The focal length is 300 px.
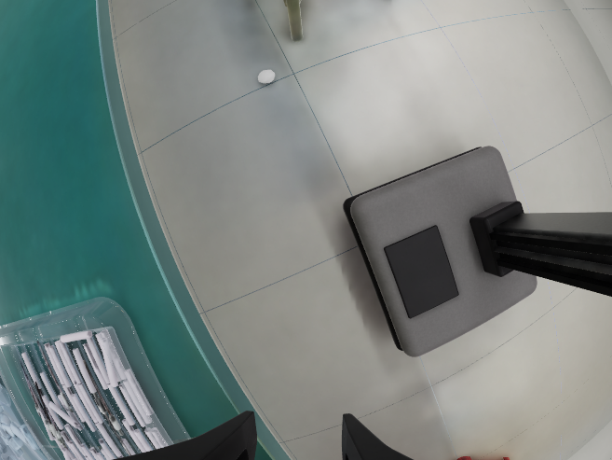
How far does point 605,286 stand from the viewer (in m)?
0.272

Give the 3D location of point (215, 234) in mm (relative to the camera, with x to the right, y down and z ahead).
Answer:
(-290, 16, 925)

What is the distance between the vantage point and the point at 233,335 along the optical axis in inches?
36.95

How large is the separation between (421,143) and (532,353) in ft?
3.172

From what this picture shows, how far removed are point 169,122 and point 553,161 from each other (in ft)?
4.791

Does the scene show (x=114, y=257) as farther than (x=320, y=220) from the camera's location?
No

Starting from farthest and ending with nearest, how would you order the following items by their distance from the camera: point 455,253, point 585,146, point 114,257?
point 585,146 → point 455,253 → point 114,257

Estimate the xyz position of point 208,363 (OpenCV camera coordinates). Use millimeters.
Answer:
(-64, 86, 173)

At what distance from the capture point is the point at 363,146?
2.930ft

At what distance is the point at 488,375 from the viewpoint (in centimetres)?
90.8

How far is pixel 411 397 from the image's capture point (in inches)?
36.38

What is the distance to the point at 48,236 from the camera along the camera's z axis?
175 millimetres

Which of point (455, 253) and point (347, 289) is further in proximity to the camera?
point (347, 289)

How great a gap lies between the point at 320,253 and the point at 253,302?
0.270m

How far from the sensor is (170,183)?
925 millimetres

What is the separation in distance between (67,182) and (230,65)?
903 mm

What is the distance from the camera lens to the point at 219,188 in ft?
3.013
